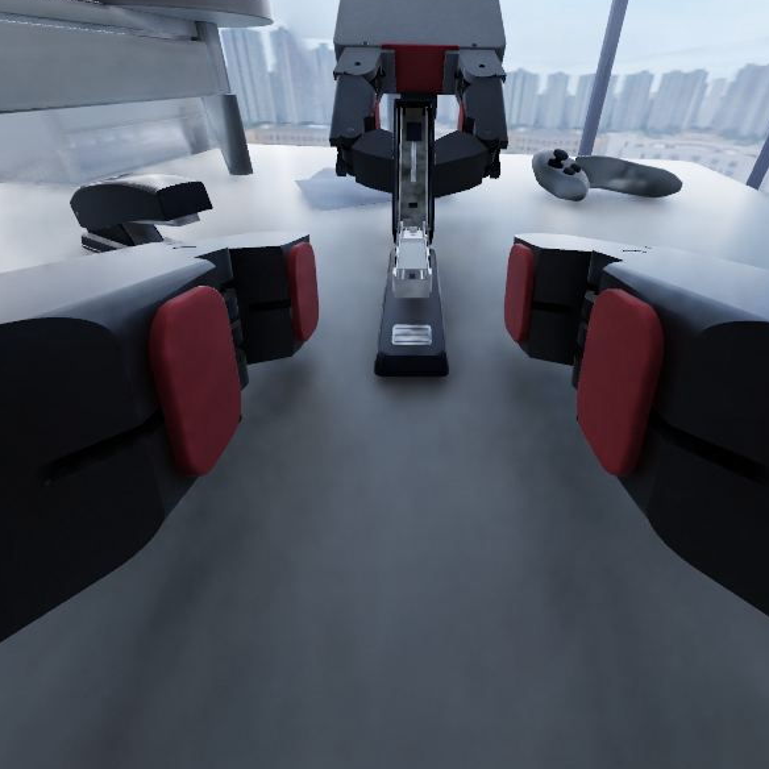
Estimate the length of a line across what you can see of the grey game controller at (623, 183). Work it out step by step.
True span ≈ 14.6 cm
Edges: (533, 170), (679, 191)
Span in pixels = √((679 − 533)² + (191 − 170)²) = 148 px
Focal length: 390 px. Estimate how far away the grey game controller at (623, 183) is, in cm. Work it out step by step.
Distance = focal length × true span ÷ span in pixels = 390 × 14.6 ÷ 148 = 38.5 cm
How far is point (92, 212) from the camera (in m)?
0.247
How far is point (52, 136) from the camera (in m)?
0.384
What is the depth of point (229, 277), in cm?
10.8
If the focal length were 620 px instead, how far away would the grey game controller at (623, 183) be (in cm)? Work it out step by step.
Distance = focal length × true span ÷ span in pixels = 620 × 14.6 ÷ 148 = 61.2 cm
